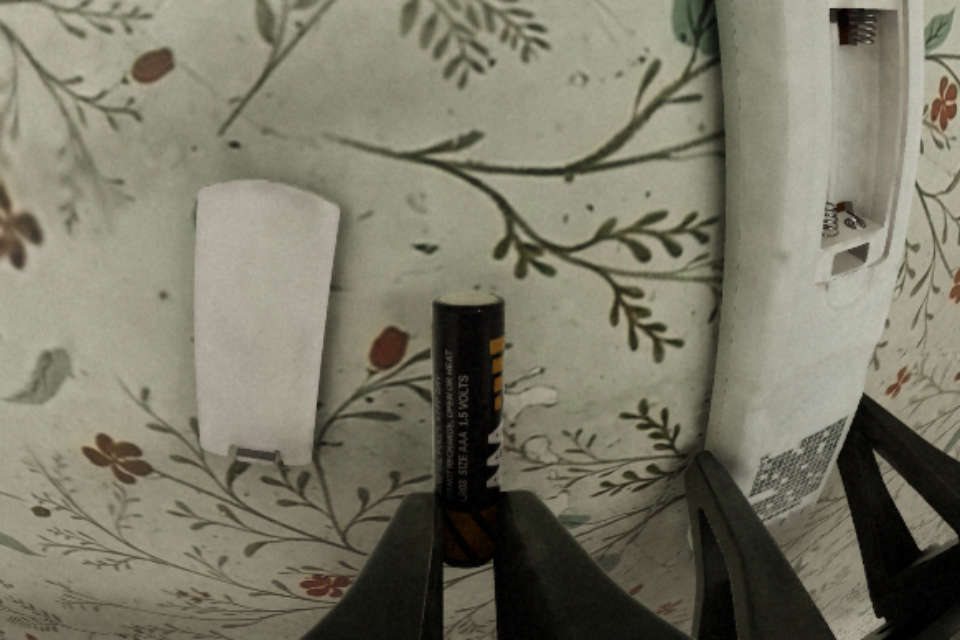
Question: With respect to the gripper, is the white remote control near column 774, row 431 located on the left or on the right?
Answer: To bring the tool in line with the white remote control near column 774, row 431, nudge it right.

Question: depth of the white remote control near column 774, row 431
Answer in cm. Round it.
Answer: Looking through the camera, the white remote control near column 774, row 431 is about 11 centimetres away.

